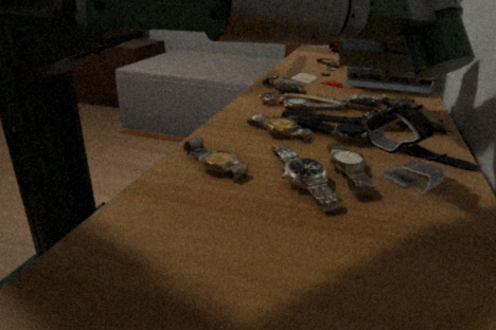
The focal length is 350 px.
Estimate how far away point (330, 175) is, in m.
0.377
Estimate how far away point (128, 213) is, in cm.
30.1
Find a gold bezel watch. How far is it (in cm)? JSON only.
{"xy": [283, 124], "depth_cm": 46.2}
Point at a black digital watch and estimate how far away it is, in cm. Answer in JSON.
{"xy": [396, 112], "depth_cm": 34.3}
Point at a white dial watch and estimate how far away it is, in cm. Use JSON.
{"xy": [344, 157], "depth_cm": 38.8}
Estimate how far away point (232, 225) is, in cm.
29.2
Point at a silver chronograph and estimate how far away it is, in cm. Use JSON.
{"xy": [306, 175], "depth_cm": 34.2}
